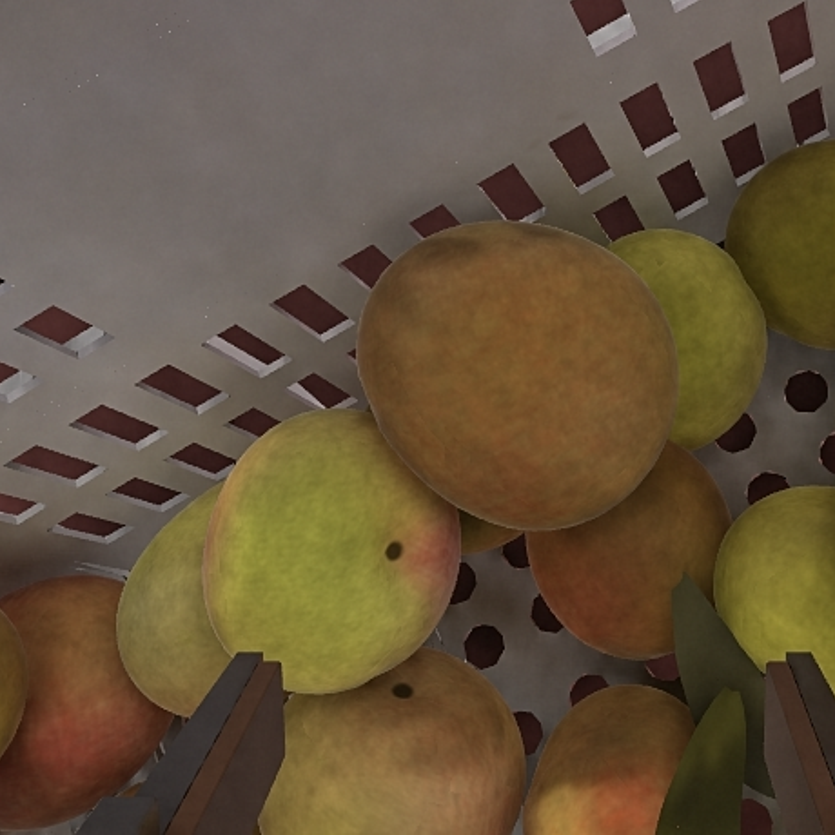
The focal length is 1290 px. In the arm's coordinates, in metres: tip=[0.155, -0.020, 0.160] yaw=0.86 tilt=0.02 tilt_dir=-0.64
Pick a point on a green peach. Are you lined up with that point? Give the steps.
Green peach: at (305, 563)
Where the gripper would land: (537, 526)
Error right in the image ≈ -0.043 m
Error up in the image ≈ 0.000 m
Image right, in the arm's axes = (cos(yaw), sin(yaw)) = (cos(0.86), sin(0.86)) = (0.652, 0.758)
Image up, in the arm's axes = (-sin(yaw), cos(yaw)) = (-0.758, 0.652)
Move = error right × image right + error up × image up = -0.043 × (0.652, 0.758) + 0.000 × (-0.758, 0.652) = (-0.028, -0.033) m
Target = tip + move = (0.155, -0.020) + (-0.028, -0.033) = (0.127, -0.053) m
Distance to move = √((-0.028)² + (-0.033)²) = 0.043 m
Lined up (within 0.02 m)? 0.043 ≥ 0.02, so no
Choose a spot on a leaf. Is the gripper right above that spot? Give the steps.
Leaf: at (716, 750)
Where the gripper would land: (537, 526)
Error right in the image ≈ 0.036 m
Error up in the image ≈ -0.044 m
Image right, in the arm's axes = (cos(yaw), sin(yaw)) = (cos(0.86), sin(0.86)) = (0.652, 0.758)
Image up, in the arm's axes = (-sin(yaw), cos(yaw)) = (-0.758, 0.652)
Move = error right × image right + error up × image up = 0.036 × (0.652, 0.758) + (-0.044) × (-0.758, 0.652) = (0.057, -0.001) m
Target = tip + move = (0.155, -0.020) + (0.057, -0.001) = (0.212, -0.021) m
Distance to move = √(0.057² + (-0.001)²) = 0.057 m
Lined up (within 0.02 m)? 0.057 ≥ 0.02, so no
